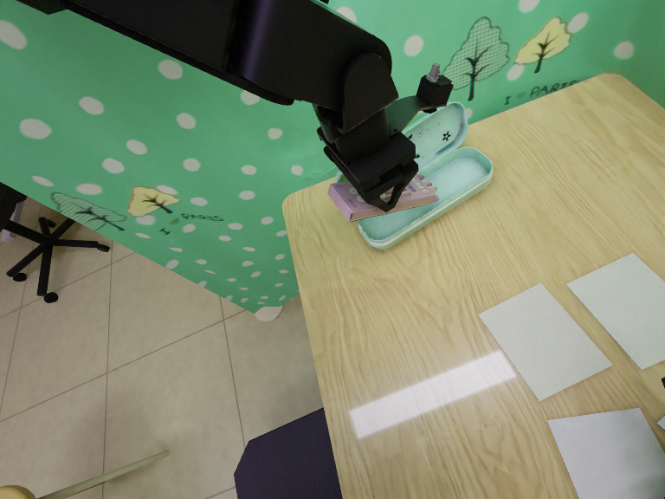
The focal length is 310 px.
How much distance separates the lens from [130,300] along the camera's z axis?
5.050 feet

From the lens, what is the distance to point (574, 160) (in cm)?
45.2

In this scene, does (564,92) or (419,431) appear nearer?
(419,431)

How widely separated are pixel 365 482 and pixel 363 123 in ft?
1.274

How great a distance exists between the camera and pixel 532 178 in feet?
1.502

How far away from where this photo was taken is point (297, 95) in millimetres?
223

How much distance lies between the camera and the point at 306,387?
1.130 metres

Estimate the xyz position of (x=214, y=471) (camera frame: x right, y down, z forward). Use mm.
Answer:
(-421, 791, 1090)

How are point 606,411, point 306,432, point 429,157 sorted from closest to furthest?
point 606,411, point 429,157, point 306,432

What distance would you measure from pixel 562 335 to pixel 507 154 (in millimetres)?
282

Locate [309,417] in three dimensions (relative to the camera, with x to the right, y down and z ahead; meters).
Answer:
(-0.064, 0.471, 0.856)

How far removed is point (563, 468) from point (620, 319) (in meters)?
0.177

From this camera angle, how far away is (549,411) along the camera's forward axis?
1.103 feet

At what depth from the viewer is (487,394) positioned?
357mm

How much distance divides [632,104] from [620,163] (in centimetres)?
11.6

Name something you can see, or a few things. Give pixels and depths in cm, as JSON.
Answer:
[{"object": "white card", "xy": [611, 288], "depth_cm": 36.9}]

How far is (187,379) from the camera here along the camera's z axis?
127.0cm

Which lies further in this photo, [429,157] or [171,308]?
[171,308]
